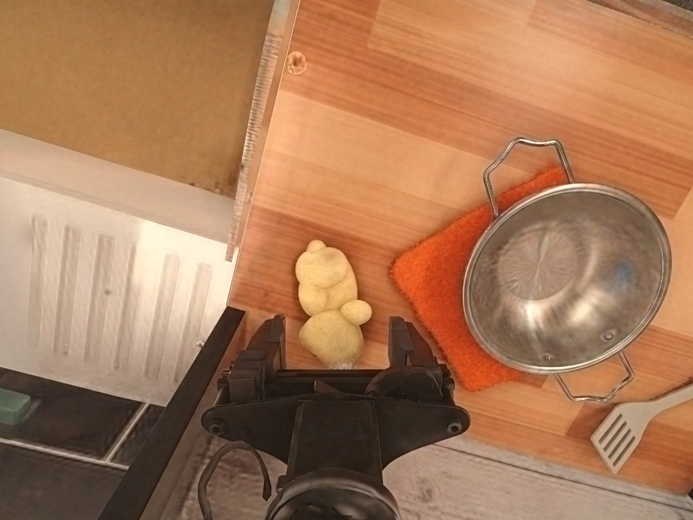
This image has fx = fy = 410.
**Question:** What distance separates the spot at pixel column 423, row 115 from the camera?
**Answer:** 20.1 cm

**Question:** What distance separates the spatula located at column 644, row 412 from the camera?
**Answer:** 25.3 cm

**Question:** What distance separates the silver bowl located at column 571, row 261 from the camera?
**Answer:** 21.8 cm

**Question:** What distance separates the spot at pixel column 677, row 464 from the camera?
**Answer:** 27.0 cm

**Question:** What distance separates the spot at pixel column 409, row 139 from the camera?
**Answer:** 20.4 cm

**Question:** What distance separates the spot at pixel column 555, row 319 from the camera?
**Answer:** 22.4 cm

